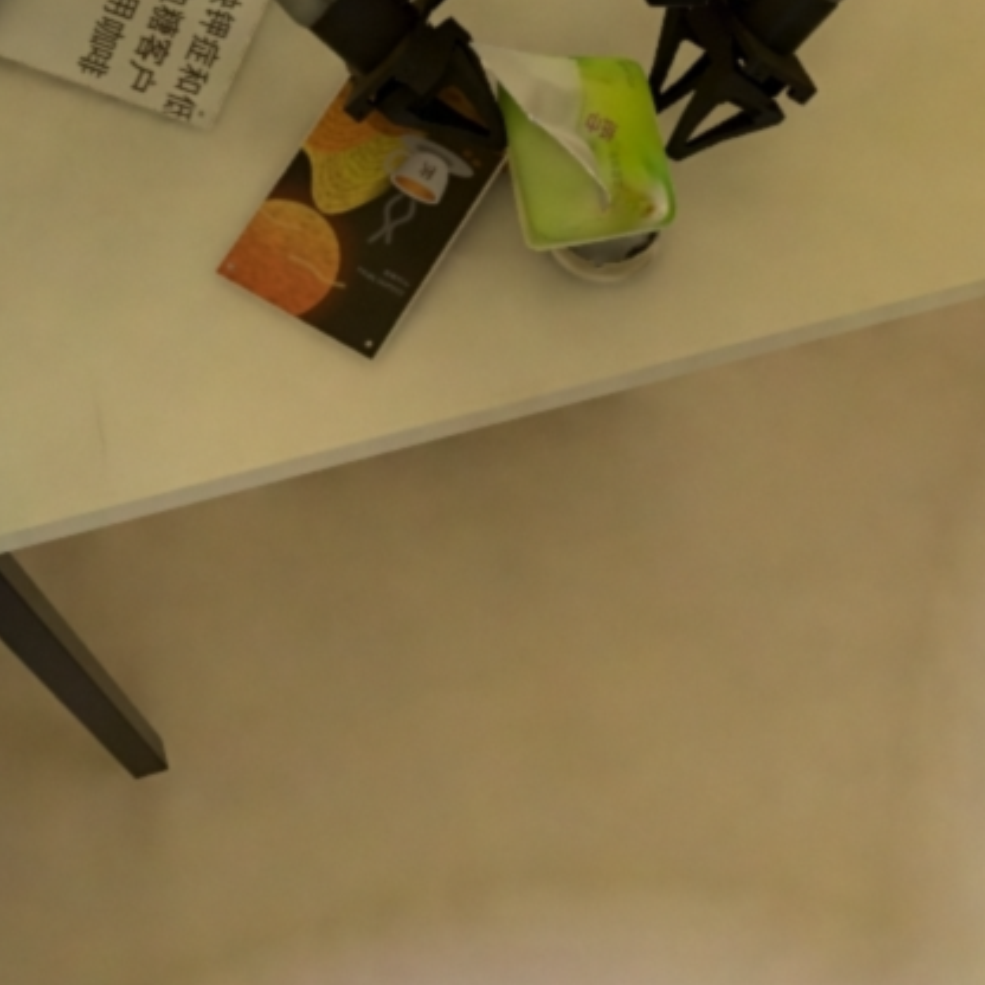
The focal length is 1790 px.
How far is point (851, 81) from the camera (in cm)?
133.6
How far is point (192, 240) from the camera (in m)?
1.24
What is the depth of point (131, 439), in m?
1.18
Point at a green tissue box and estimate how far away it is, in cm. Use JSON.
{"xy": [600, 188], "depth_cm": 114.3}
